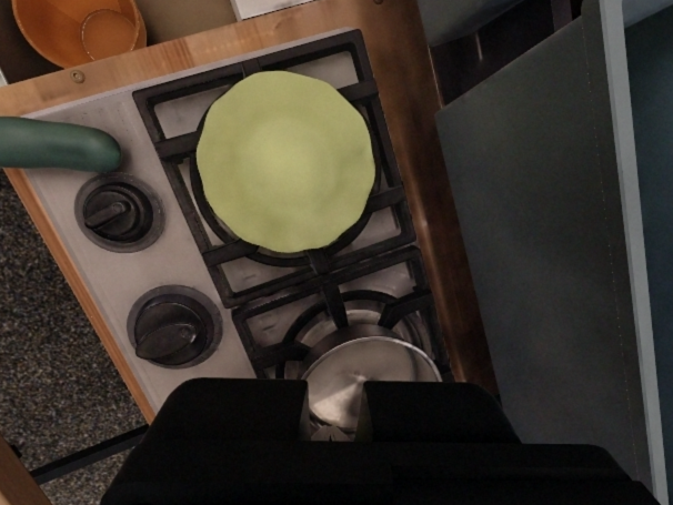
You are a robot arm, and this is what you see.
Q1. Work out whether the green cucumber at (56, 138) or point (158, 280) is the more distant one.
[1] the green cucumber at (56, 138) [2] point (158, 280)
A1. 2

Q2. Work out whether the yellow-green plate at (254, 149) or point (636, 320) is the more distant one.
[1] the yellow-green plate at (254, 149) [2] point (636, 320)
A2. 1

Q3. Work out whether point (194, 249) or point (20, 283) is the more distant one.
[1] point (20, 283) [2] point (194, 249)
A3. 1

